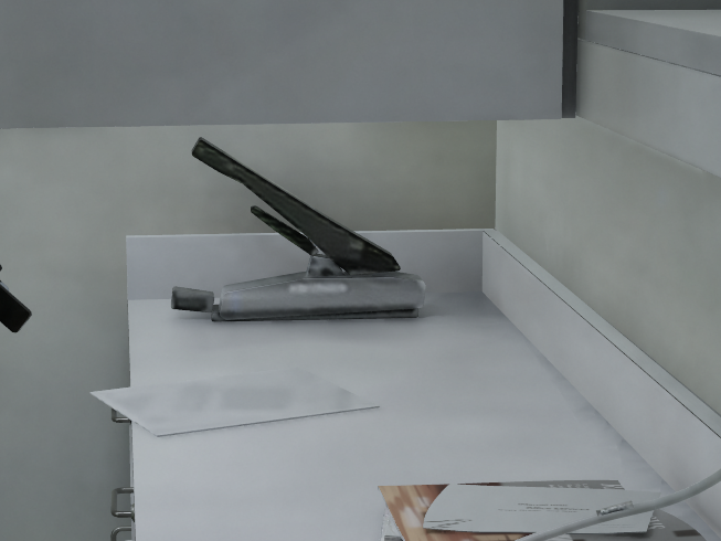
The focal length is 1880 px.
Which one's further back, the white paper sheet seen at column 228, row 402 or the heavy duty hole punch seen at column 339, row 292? the heavy duty hole punch
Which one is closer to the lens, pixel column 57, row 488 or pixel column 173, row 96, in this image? pixel column 173, row 96
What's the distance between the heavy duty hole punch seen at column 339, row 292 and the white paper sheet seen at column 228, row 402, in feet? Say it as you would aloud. two feet
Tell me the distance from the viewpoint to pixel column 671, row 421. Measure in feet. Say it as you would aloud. seven feet
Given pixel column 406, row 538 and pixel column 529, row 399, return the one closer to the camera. pixel column 406, row 538
